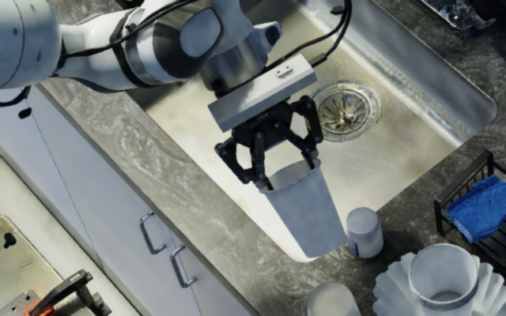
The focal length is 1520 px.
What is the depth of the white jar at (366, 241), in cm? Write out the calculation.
True span ≈ 4.7 cm
Opposite edges: (348, 244), (382, 239)
Apparent span = √((382 - 348)² + (244 - 239)²) = 34 px
Depth = focal length × true span / apparent span = 1520 × 4.7 / 34 = 210.1 cm
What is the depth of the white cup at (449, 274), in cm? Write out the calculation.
True span ≈ 8.9 cm
Opposite edges: (407, 274), (478, 274)
Apparent span = 478 - 407 = 71 px
Depth = focal length × true span / apparent span = 1520 × 8.9 / 71 = 190.5 cm
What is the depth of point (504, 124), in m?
2.207
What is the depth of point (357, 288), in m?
2.093
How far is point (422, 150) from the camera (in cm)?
238.1
